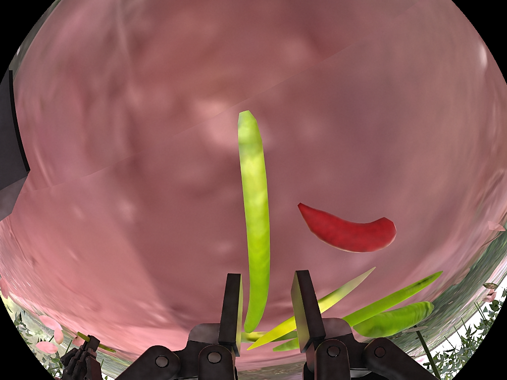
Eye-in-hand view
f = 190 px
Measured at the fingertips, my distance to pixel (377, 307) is 0.121 metres.
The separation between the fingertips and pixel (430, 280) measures 0.183 metres.
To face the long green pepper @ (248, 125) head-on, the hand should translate 0.009 metres to the left and 0.078 metres up.
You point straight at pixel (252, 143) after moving 0.008 metres to the left and 0.071 metres up.
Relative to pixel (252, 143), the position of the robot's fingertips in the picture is lower.
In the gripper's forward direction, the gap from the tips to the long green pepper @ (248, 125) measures 0.008 metres.
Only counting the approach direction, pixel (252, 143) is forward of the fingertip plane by 0.007 metres.
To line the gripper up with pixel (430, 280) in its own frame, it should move 0.176 metres to the right and 0.050 metres down.
